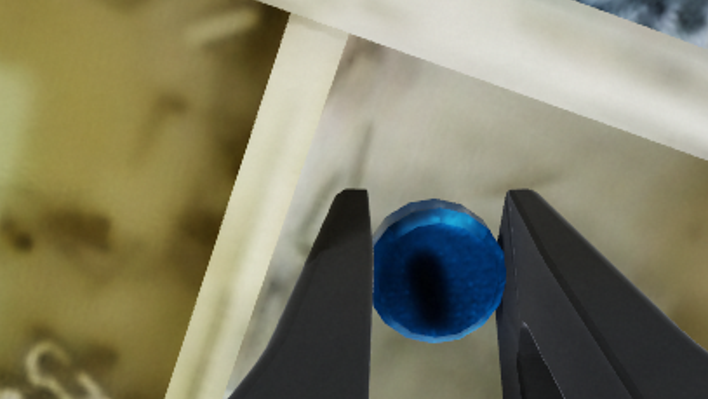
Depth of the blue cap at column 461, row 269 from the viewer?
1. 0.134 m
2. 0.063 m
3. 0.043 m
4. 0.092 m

4

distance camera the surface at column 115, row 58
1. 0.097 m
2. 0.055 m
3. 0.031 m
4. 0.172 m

1

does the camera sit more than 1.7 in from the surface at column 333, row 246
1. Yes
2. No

1

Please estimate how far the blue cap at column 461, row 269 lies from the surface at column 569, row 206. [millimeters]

19 mm

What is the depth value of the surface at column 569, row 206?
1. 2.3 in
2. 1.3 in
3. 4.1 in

3

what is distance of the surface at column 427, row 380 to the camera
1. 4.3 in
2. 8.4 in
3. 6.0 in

1

